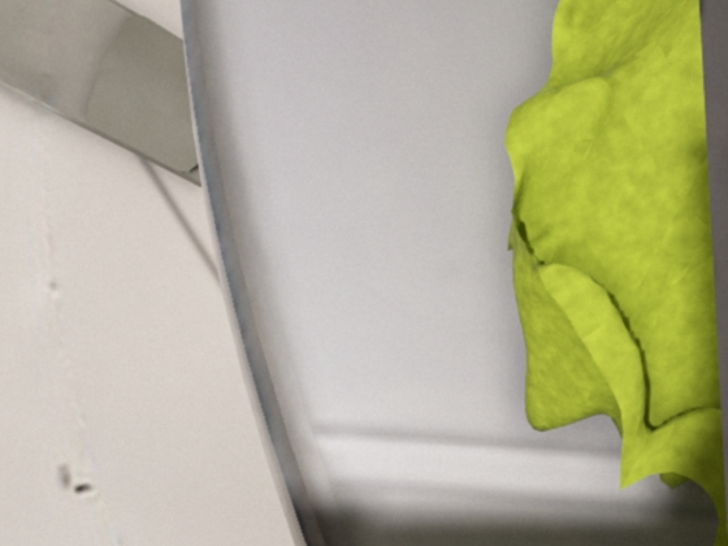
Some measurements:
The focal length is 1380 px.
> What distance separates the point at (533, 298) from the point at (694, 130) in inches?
1.4 in
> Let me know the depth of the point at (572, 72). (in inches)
9.3 in
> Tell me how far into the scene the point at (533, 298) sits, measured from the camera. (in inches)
8.6 in
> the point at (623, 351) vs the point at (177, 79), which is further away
The point at (177, 79)
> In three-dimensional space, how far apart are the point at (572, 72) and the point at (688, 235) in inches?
1.4 in
